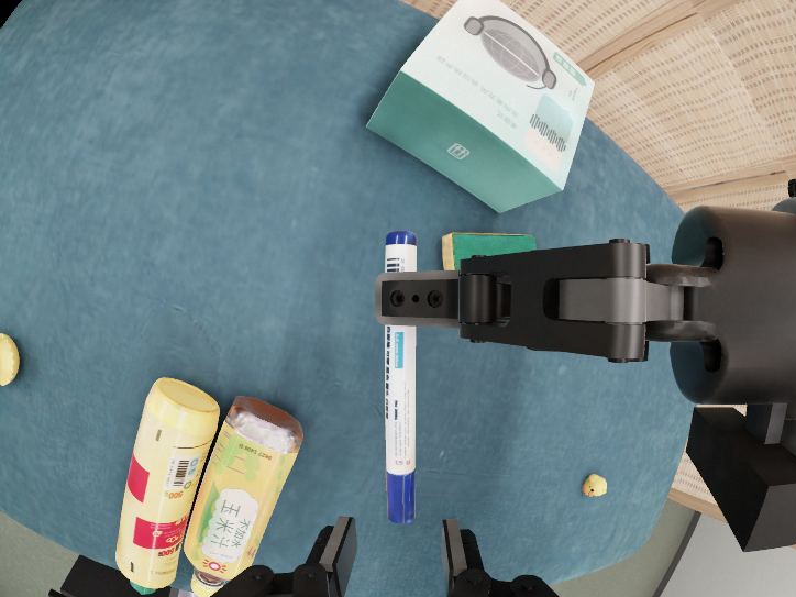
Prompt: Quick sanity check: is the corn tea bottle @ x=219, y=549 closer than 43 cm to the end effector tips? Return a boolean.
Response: true

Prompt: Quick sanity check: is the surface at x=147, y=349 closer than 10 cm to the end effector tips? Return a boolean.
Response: false

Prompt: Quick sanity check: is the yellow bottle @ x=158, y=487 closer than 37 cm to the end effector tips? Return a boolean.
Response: true

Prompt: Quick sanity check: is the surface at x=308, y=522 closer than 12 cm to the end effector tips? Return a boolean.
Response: false

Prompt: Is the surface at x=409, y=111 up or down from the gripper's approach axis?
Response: up

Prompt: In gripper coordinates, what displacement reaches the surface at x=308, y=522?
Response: left 9.6 cm, down 9.9 cm, forward 14.1 cm

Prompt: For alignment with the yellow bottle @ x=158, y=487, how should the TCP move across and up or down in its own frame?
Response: left 17.7 cm, down 2.3 cm

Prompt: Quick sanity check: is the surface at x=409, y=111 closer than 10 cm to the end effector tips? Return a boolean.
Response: false

